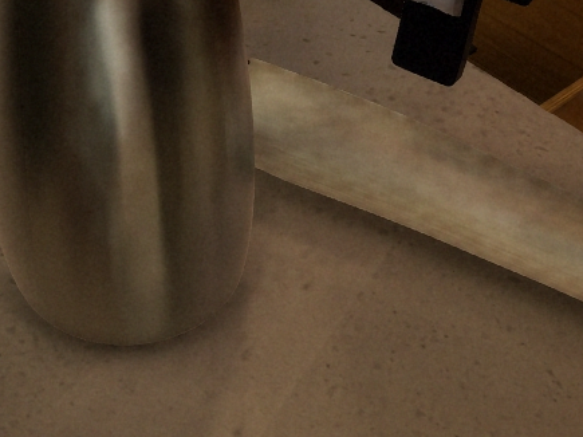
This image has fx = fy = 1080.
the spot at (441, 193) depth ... 37 centimetres
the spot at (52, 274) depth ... 33 centimetres
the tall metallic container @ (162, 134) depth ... 30 centimetres
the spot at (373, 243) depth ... 40 centimetres
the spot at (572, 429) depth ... 35 centimetres
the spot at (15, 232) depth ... 33 centimetres
